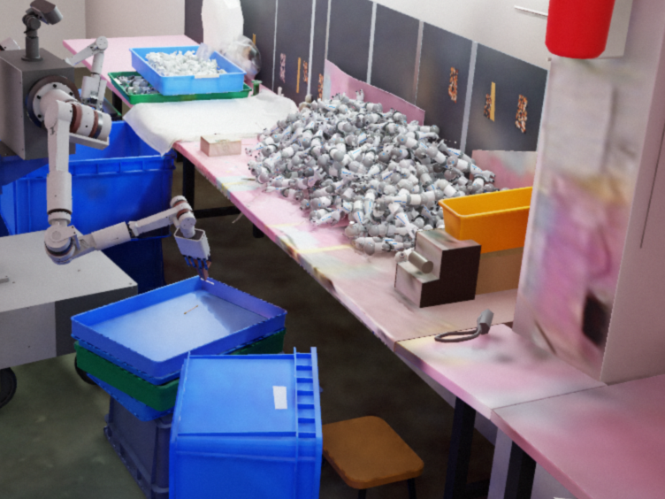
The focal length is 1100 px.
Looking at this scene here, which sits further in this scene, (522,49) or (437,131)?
(437,131)

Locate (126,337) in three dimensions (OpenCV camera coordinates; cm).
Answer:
(-58.8, 25.1, 310.6)

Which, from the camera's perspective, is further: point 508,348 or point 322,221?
point 322,221

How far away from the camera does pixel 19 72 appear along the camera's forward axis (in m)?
3.170

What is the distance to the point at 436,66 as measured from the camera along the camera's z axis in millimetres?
3532

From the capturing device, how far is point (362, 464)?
3.077m

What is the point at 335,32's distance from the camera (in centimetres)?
413.5

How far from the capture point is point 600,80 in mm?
2343

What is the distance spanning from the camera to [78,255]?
2.926 m

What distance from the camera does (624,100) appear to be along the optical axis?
2282 millimetres

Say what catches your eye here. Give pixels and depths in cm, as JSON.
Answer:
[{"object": "blue bin", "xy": [235, 317], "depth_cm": 331.8}, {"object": "crate", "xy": [276, 428], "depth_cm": 252.8}, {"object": "wooden stool", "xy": [356, 450], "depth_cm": 313.7}]

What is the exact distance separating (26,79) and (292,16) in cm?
154.4

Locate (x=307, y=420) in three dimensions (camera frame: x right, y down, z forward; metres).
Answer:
(-0.059, 0.397, 2.551)

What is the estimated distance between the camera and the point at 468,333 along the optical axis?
2652 millimetres

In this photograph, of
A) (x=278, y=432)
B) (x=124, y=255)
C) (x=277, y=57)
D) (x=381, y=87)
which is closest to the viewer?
(x=278, y=432)

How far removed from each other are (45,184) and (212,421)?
64.84 inches

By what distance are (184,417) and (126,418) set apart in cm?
74.8

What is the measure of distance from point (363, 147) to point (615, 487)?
5.312ft
